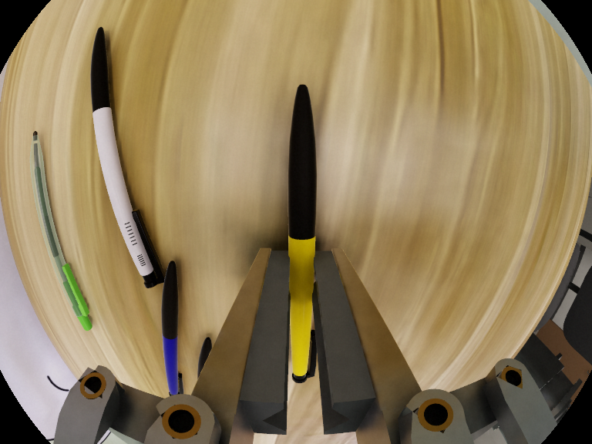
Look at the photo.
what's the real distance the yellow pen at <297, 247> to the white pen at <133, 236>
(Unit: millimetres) 76
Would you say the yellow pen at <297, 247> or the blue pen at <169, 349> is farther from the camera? blue pen
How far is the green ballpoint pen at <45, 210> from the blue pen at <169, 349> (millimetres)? 121
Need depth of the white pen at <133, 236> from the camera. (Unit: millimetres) 87
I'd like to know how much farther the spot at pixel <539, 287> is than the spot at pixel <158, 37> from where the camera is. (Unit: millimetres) 55
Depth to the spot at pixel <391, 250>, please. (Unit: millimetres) 100
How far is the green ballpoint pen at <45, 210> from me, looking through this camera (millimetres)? 81
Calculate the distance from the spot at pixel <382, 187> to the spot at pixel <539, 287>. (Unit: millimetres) 214
